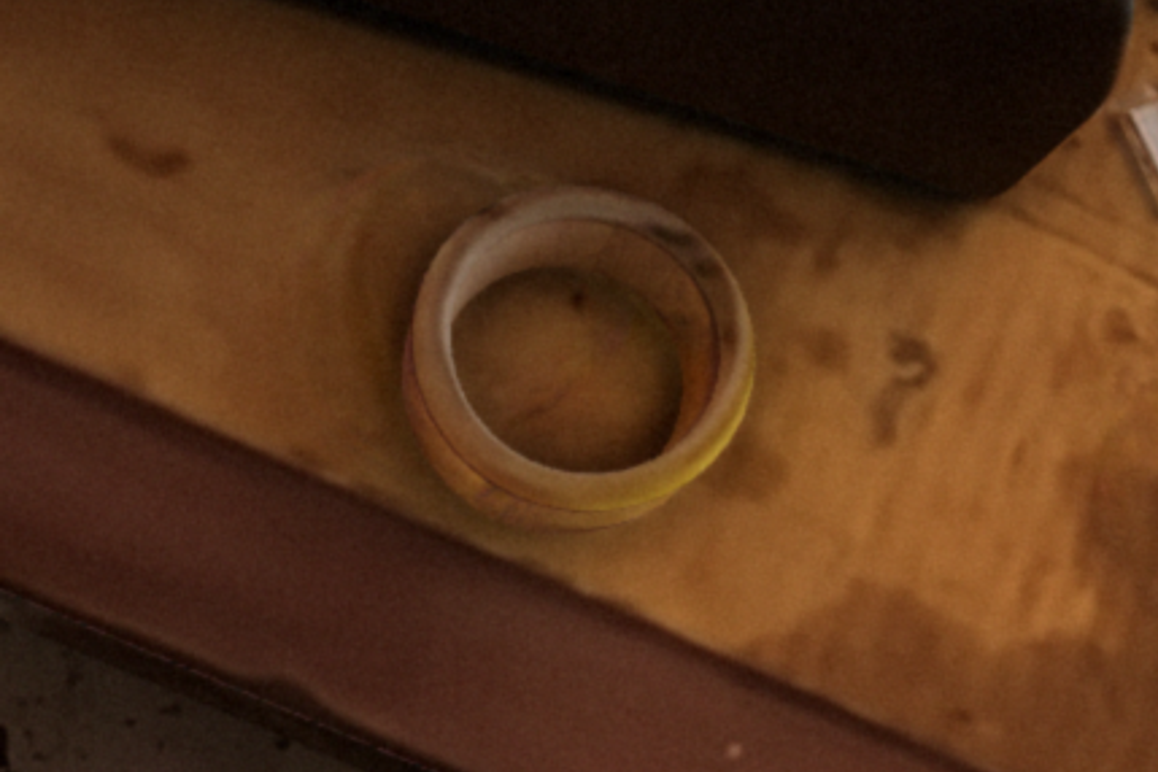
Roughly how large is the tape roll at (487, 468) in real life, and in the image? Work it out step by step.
Actual span ≈ 4.8 cm
Edge pixels: (437, 471), (706, 241)
Span in pixels = √((706 − 437)² + (471 − 241)²) = 354 px
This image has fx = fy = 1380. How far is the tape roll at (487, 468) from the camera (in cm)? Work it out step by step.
Distance from the camera = focal length × actual span ÷ span in pixels = 1380 × 4.8 ÷ 354 = 18.7 cm
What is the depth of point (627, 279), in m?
0.204
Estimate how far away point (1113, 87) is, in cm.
18.7
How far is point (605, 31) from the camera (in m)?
0.197
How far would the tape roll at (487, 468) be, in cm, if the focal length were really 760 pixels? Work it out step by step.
Distance from the camera = focal length × actual span ÷ span in pixels = 760 × 4.8 ÷ 354 = 10.3 cm
